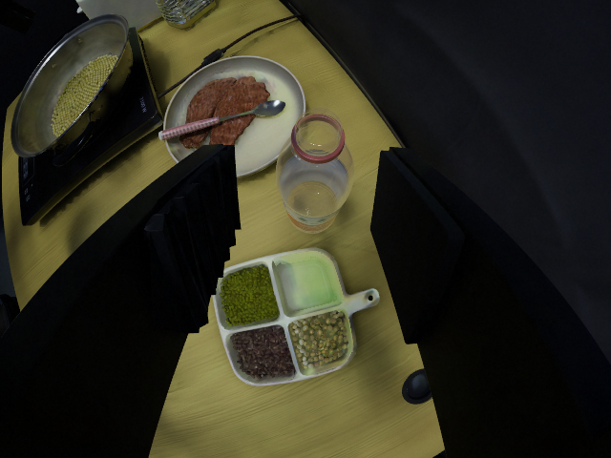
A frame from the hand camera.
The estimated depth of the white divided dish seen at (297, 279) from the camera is thirty-five centimetres.
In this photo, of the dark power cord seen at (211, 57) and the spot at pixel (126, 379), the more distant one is the dark power cord seen at (211, 57).
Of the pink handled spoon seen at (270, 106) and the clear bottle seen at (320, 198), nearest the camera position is the clear bottle.
